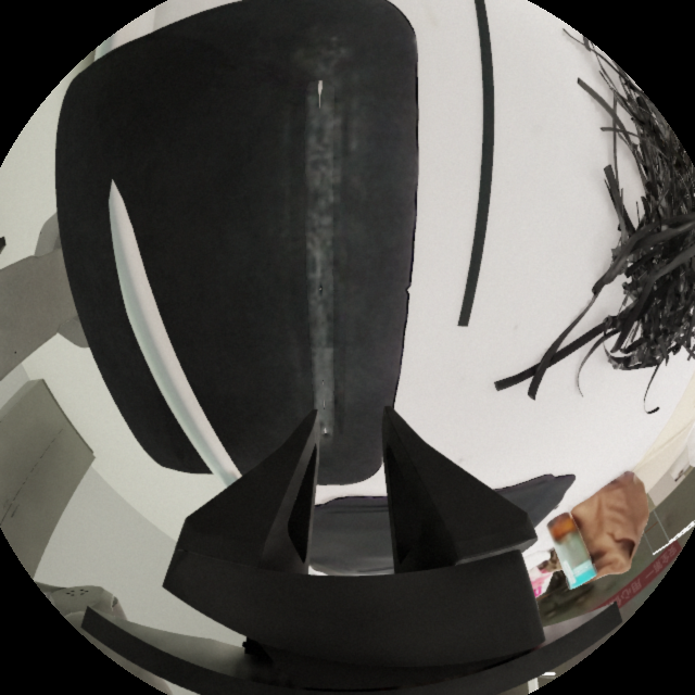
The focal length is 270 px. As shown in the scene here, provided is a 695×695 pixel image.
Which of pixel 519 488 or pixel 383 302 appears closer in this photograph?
pixel 383 302

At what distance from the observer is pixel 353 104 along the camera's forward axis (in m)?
0.108

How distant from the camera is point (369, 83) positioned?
0.100 metres

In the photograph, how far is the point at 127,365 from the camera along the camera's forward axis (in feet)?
0.617

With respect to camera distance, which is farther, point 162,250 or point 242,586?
point 162,250

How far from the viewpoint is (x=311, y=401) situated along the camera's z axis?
21.1cm

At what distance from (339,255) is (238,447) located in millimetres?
209

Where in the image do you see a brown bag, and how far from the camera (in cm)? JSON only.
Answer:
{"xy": [602, 514], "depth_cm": 34.5}

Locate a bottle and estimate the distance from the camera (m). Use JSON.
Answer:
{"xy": [567, 535], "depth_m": 0.369}

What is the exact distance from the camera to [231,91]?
98mm

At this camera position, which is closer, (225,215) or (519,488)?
(225,215)

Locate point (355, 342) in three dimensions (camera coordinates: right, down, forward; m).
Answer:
(0.006, -0.003, 0.184)

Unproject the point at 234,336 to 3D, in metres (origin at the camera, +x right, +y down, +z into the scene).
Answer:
(-0.081, -0.008, 0.181)

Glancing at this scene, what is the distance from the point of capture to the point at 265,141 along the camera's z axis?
118 mm

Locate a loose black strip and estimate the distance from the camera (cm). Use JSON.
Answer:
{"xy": [575, 345], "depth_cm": 17.5}

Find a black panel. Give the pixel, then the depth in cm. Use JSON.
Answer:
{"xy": [293, 282], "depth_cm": 16.3}

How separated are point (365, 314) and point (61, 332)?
1.044m

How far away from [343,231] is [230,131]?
0.315 feet

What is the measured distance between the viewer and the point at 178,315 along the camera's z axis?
0.172 meters

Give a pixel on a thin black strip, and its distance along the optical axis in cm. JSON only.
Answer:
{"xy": [487, 163], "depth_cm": 12.2}

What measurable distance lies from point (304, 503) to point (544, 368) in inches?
8.34

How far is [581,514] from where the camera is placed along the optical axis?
385 mm
